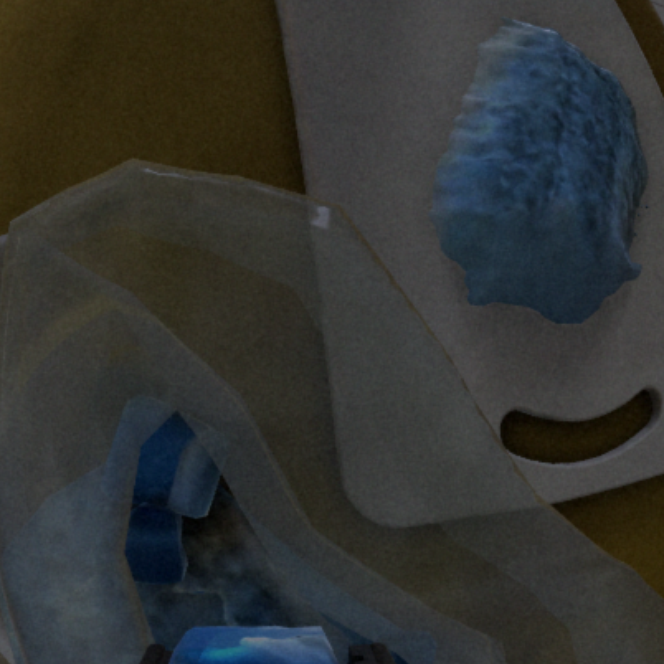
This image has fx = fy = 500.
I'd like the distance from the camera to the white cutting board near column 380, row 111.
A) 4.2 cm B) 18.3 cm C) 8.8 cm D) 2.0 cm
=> B
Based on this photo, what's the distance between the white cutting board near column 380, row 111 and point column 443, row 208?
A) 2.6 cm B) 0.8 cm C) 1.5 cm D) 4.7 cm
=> D
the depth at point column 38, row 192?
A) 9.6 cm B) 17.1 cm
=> B
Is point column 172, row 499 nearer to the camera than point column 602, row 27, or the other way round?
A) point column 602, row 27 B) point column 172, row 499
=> B
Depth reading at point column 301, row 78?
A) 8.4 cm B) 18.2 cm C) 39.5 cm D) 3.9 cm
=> B
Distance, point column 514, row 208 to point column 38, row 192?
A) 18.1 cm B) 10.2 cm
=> A
